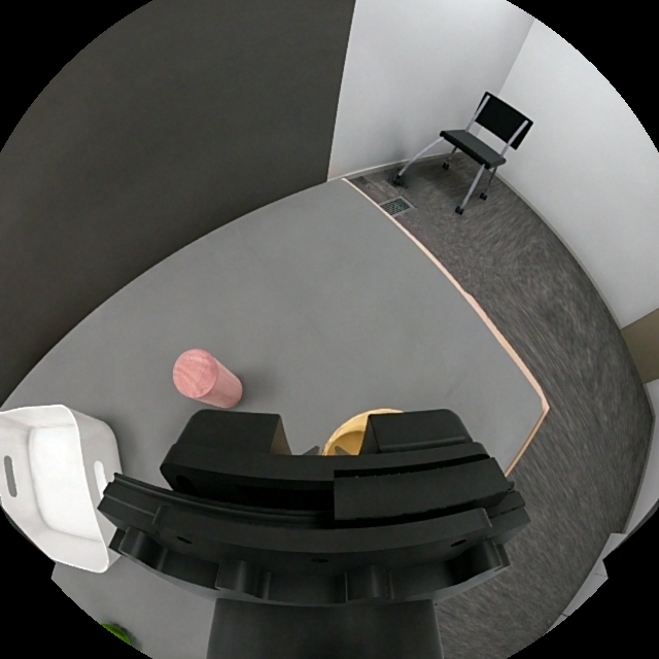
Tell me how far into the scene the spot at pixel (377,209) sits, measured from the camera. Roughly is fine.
45 centimeters.
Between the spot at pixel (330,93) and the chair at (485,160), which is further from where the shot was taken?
The chair at (485,160).
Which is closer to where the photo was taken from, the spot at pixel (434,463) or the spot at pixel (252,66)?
The spot at pixel (434,463).
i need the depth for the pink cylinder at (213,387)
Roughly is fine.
20 centimeters.
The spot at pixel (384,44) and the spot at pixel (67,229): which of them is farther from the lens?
The spot at pixel (384,44).
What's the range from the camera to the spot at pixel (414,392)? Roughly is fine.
32 centimeters.
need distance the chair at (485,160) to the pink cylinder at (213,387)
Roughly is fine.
200 centimeters.
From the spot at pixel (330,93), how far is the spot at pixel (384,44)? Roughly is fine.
121 centimeters.
